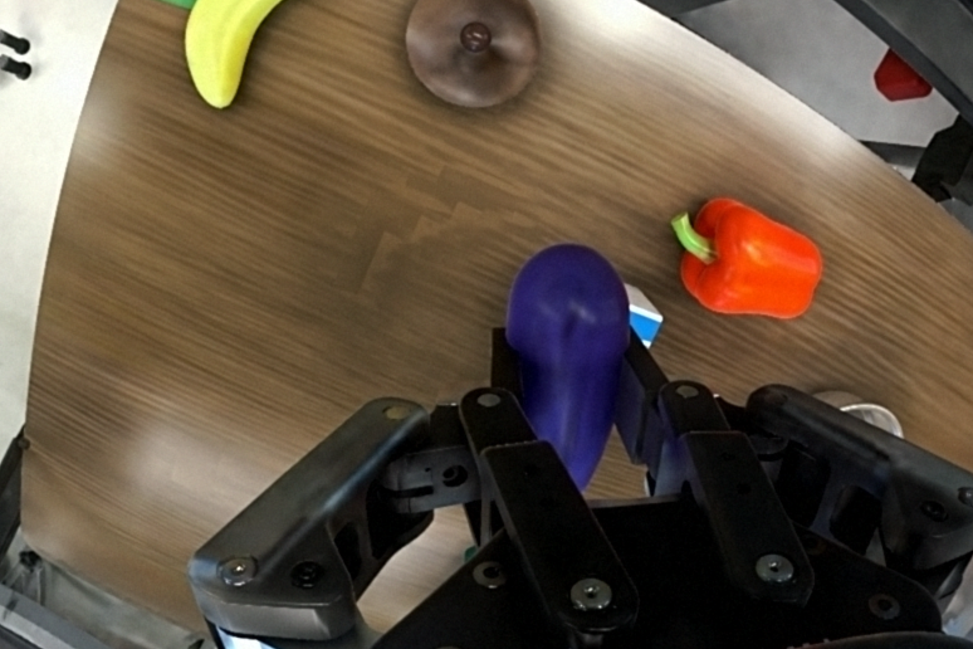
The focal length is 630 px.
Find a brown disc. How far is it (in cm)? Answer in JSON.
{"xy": [493, 55], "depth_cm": 23.4}
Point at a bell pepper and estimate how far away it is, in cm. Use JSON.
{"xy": [757, 257], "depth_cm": 23.2}
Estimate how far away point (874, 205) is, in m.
0.271
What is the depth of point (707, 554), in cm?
8.2
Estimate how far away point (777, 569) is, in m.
0.070
